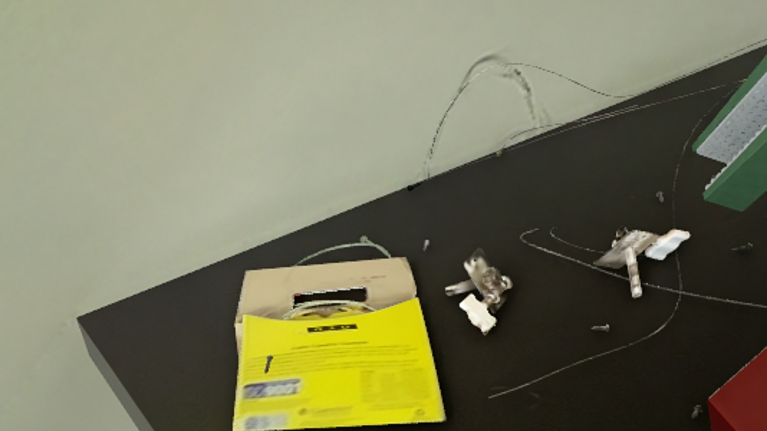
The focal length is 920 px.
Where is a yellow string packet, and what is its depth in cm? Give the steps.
Position in the image: (375, 339)
Edges: (237, 338), (426, 327)
Size in the image = √((426 - 237)² + (338 - 327)²) = 189 px
Physical size ≈ 10.7 cm
Depth = focal length · physical size / size in the image = 920 · 10.7 / 189 = 52.1 cm
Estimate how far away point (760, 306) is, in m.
0.484
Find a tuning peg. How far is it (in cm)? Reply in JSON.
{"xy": [628, 242], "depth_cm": 51.9}
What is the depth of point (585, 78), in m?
0.715
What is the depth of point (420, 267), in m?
0.584
